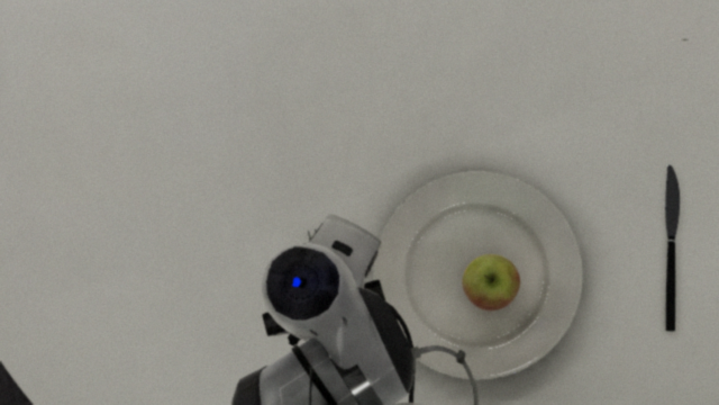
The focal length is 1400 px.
How far is point 330,105 from me, looking through this camera? Roughly is fine. Don't use digits.

six feet

Q: distance between the apple at 481,277 and point 330,105? Roughly is fine. Don't use digits.

one foot

How far from the camera would you say the silver table knife at 672,205 is? Roughly is fine. Don't use digits.

six feet

